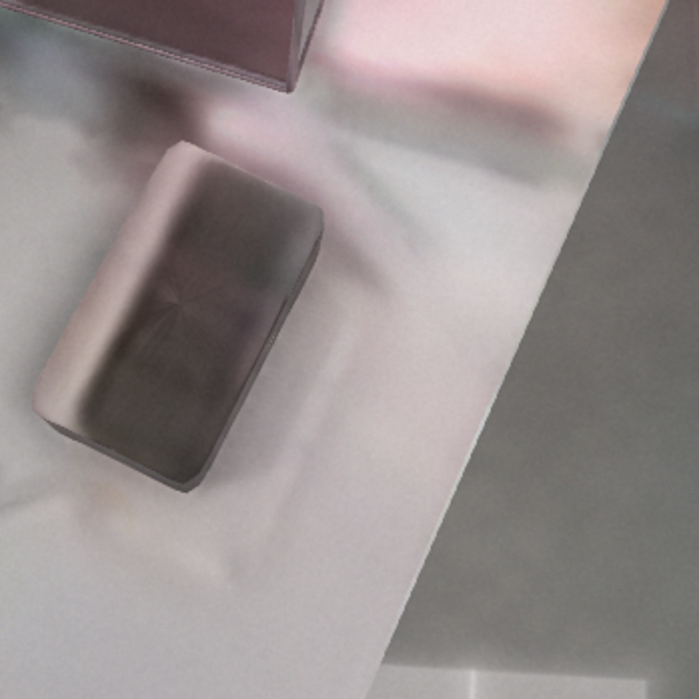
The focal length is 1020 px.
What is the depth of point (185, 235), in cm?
36.4
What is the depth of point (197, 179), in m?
0.368
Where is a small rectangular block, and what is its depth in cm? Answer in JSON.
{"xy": [159, 383], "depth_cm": 35.2}
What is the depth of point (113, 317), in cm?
35.7
